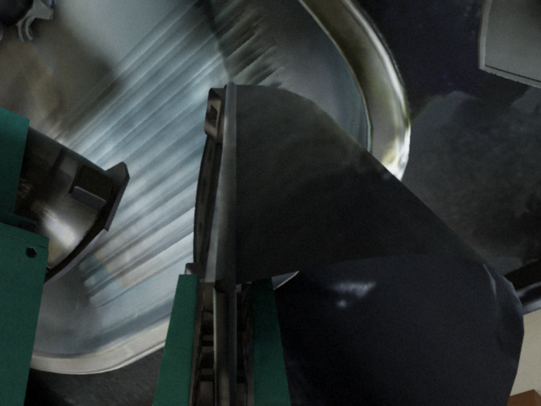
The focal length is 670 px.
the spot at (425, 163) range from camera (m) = 0.352
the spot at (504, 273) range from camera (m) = 0.388
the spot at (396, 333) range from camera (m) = 0.229
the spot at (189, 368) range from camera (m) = 0.117
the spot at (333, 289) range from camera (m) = 0.257
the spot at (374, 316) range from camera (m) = 0.238
